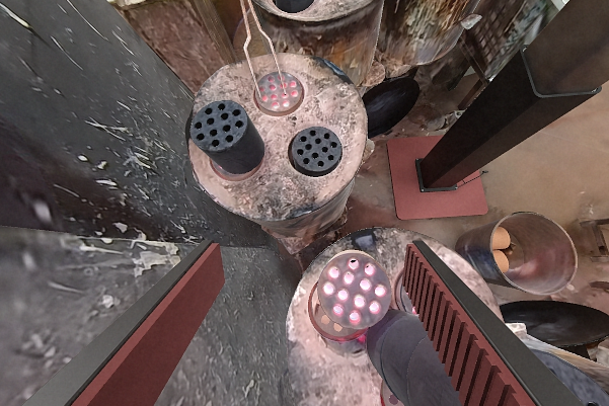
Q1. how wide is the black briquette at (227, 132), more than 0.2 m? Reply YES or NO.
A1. NO.

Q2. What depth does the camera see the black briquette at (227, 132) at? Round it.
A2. The camera is 0.39 m from the black briquette at (227, 132).

